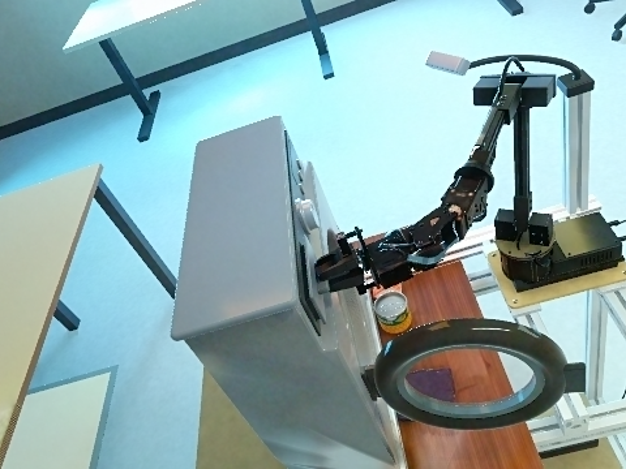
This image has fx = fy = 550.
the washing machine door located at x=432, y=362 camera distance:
27.9 inches
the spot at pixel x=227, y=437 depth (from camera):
47.7 inches
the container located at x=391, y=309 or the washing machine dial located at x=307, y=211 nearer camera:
the washing machine dial
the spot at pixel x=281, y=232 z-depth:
25.1 inches
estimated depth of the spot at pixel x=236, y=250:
25.2 inches
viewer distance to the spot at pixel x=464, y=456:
34.3 inches
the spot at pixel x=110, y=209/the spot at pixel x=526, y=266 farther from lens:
the spot at pixel x=110, y=209
